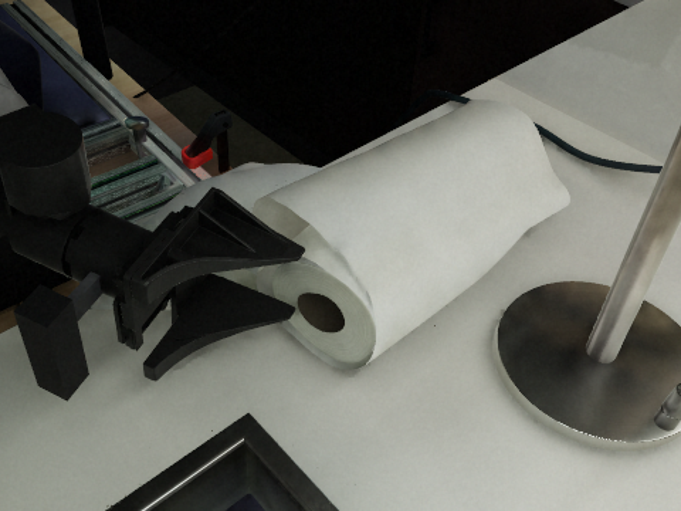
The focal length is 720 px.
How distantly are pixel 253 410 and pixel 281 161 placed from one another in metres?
1.734

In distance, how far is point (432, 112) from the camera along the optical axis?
891 millimetres

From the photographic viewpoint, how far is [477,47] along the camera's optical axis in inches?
59.89

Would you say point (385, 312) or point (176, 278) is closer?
point (176, 278)

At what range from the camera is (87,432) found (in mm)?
545

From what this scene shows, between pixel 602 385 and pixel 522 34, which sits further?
pixel 522 34

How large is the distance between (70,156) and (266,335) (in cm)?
23.5

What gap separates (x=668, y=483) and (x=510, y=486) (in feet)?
0.390

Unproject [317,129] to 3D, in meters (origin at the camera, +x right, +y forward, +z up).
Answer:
(-0.069, 2.101, 0.369)

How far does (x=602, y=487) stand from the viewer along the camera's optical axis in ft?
1.748

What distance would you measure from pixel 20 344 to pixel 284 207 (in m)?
0.255

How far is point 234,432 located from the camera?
1.803 feet

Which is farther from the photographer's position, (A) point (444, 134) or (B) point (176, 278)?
(A) point (444, 134)

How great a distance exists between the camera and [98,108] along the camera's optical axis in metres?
0.985

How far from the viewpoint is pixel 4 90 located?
53.5cm

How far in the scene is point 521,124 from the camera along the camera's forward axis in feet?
2.274

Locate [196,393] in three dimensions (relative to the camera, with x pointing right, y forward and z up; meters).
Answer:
(-0.116, 0.575, -0.112)
